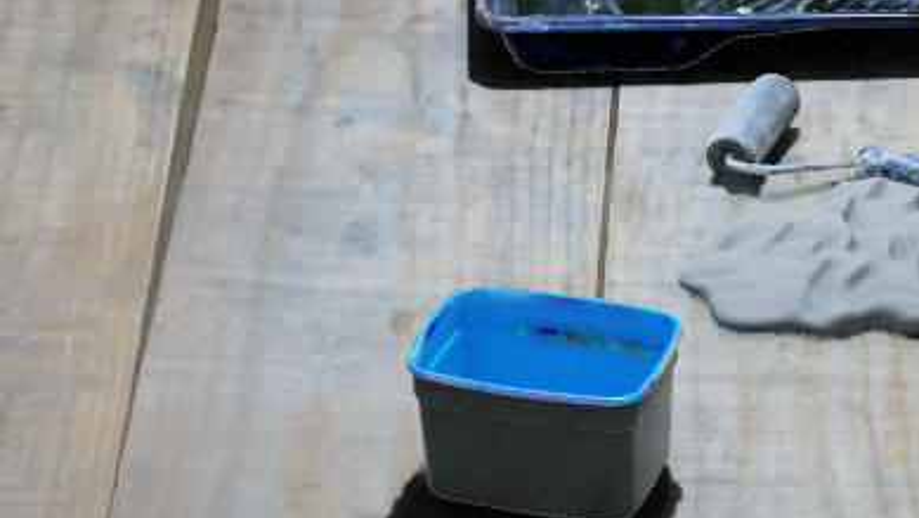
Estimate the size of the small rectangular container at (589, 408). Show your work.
True size ≈ 15.3 cm
Opposite edges: (413, 387), (670, 419)
Size in the image = √((670 − 413)² + (419 − 387)²) = 259 px
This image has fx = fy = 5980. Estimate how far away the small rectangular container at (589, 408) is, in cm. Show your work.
Depth = focal length × true size ÷ size in the image = 5980 × 15.3 ÷ 259 = 353.3 cm
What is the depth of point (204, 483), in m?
3.506
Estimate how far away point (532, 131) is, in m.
3.893
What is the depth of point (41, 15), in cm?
403.9
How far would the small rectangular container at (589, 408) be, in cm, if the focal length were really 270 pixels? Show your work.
Depth = focal length × true size ÷ size in the image = 270 × 15.3 ÷ 259 = 15.9 cm
